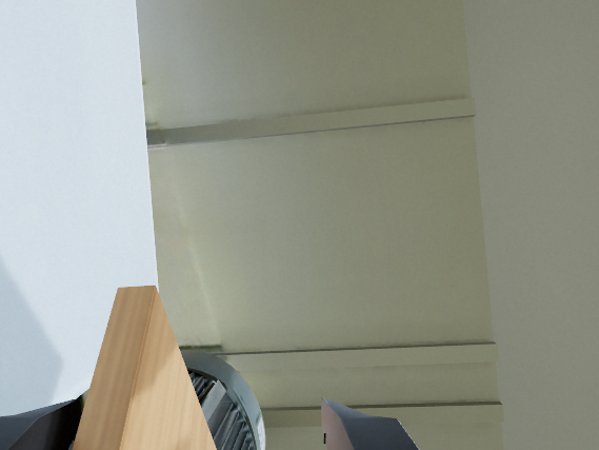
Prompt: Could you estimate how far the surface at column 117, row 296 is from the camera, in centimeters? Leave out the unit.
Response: 15.5

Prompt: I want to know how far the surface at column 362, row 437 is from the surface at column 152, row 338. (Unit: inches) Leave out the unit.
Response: 2.5

